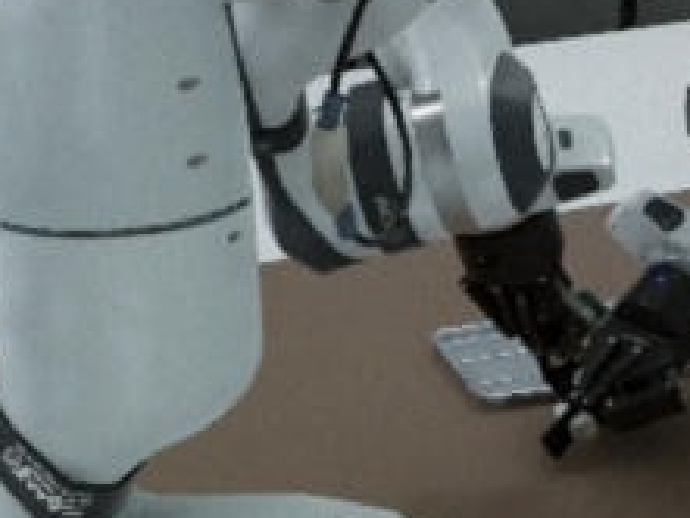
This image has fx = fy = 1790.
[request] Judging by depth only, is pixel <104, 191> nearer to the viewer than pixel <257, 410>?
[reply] yes
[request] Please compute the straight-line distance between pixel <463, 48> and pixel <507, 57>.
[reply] approximately 36mm
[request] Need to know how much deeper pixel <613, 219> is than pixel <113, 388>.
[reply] approximately 743mm
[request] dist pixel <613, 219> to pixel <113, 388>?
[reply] approximately 808mm
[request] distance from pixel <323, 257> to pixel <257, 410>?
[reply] approximately 392mm
